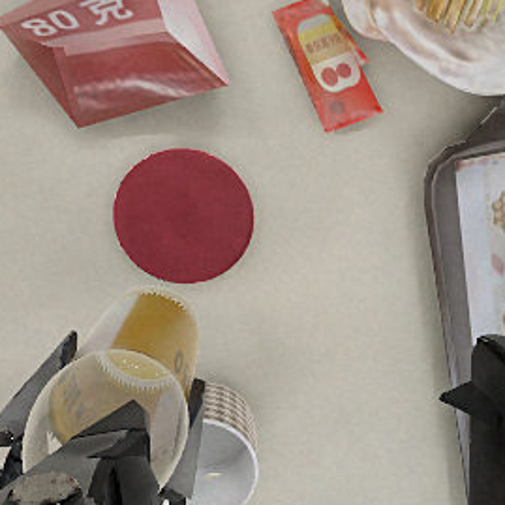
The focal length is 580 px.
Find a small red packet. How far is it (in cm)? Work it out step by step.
Location: (318, 34)
Edge pixels: (303, 0), (358, 121)
Size in the image = sqrt((358 - 303)^2 + (121 - 0)^2) = 133 px
Physical size ≈ 8.1 cm
Distance = focal length * physical size / size in the image = 580 * 8.1 / 133 = 35.3 cm
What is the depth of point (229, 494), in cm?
39.5
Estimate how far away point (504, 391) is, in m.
0.086
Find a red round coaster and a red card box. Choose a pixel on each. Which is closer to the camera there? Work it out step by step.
Red round coaster: pixel (188, 235), depth ≈ 38.5 cm
Red card box: pixel (147, 61), depth ≈ 32.2 cm
Comparison: 32.2 < 38.5
Closer to the camera: red card box
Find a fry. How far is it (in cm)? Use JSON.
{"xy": [451, 23], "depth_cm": 34.7}
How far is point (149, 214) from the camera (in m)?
0.378
